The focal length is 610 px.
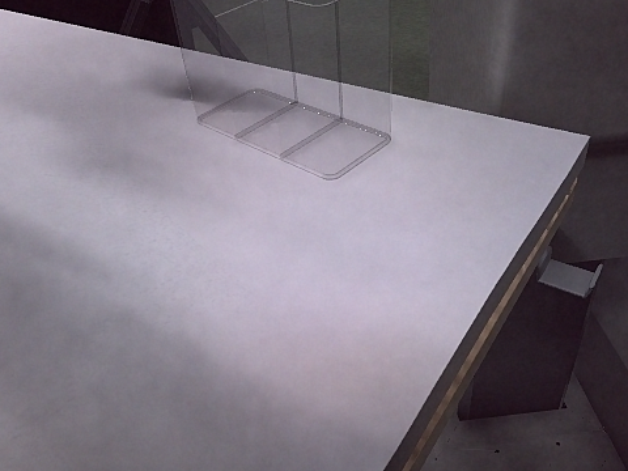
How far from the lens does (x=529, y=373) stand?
64.6 centimetres

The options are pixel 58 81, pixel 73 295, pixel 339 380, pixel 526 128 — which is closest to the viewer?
pixel 339 380

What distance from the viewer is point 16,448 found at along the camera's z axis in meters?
0.23

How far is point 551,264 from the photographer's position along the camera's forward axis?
0.35 meters

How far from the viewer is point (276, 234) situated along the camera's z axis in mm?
319

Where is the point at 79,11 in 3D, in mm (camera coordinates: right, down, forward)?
(-740, -707, 1932)

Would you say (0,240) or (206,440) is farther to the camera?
(0,240)

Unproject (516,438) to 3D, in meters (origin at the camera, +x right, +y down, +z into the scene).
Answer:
(0.219, 0.221, 0.667)

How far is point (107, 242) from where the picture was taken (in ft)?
1.06

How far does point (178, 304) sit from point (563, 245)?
0.35 meters

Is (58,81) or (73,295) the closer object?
(73,295)

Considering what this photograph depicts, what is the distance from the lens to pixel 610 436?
654mm

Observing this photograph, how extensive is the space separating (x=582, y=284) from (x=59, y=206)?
299 millimetres

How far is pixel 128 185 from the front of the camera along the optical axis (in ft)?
1.20

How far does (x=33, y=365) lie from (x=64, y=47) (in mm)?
383

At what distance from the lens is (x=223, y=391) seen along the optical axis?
0.24 metres

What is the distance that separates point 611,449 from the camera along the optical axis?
646 millimetres

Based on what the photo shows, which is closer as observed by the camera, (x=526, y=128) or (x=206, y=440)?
(x=206, y=440)

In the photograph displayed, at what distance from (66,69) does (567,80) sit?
39.1 cm

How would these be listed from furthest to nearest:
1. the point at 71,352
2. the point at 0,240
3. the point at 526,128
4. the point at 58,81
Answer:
the point at 58,81
the point at 526,128
the point at 0,240
the point at 71,352

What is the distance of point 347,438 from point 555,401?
535 millimetres

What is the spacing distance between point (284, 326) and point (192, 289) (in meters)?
0.05

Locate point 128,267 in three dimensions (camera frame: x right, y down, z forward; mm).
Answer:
(-93, 16, 307)
